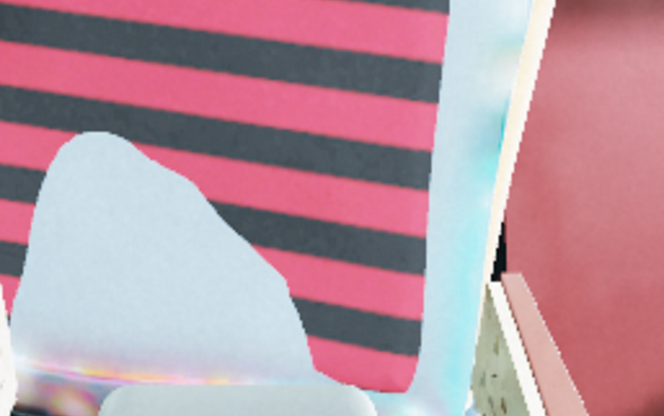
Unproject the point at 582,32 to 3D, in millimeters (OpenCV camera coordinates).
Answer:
(143, -101, 620)

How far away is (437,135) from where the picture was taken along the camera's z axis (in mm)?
305

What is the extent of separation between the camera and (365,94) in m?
0.304

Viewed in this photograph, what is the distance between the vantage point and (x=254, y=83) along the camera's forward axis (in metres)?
0.308

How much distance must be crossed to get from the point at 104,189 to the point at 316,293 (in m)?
0.074

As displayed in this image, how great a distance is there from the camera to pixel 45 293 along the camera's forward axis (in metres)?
0.335

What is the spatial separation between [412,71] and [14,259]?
0.466ft

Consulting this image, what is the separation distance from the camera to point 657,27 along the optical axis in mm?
613

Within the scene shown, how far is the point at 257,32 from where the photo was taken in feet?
1.003

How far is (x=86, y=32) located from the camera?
31.7 centimetres

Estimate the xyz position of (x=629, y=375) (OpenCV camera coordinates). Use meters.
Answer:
(0.175, 0.100, 0.634)

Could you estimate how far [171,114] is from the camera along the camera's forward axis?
31.6 centimetres

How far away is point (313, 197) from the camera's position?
312 mm

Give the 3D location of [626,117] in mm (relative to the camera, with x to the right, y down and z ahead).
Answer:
(169, -52, 621)
